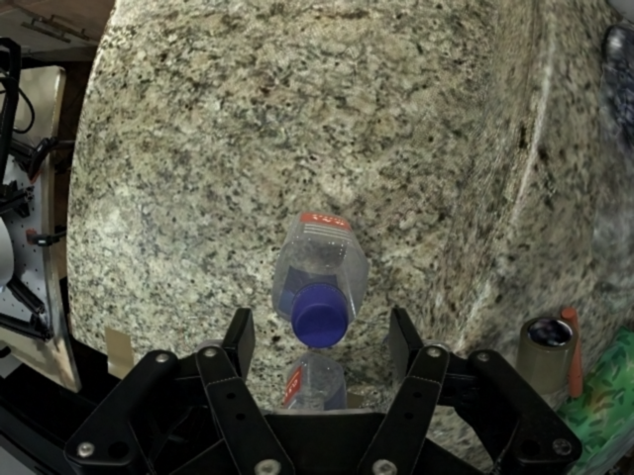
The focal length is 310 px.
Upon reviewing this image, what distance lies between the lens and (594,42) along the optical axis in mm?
159

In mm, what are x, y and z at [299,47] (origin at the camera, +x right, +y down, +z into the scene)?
(-18, -198, 276)

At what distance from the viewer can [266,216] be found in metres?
0.319

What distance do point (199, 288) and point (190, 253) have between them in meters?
0.043

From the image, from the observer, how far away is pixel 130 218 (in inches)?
12.55

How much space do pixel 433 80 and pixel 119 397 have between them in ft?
1.165

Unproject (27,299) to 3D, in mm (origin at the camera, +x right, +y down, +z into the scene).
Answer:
(-566, 121, 400)

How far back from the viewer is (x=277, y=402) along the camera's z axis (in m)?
0.380

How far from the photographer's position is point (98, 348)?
14.45 inches

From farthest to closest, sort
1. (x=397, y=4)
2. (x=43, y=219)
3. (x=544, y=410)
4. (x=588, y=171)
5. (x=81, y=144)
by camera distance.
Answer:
(x=43, y=219), (x=81, y=144), (x=397, y=4), (x=588, y=171), (x=544, y=410)

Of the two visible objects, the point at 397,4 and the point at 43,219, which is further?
the point at 43,219

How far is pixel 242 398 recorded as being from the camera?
74 mm

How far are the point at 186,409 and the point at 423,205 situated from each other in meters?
0.291

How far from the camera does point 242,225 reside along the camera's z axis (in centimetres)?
32.1

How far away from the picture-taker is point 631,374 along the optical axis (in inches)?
7.27

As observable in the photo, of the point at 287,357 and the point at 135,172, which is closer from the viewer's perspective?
the point at 135,172

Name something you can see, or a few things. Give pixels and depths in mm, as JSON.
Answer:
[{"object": "brown roll", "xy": [536, 358], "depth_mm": 185}, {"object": "drawer", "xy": [44, 54], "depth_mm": 750}]

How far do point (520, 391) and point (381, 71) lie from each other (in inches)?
11.95
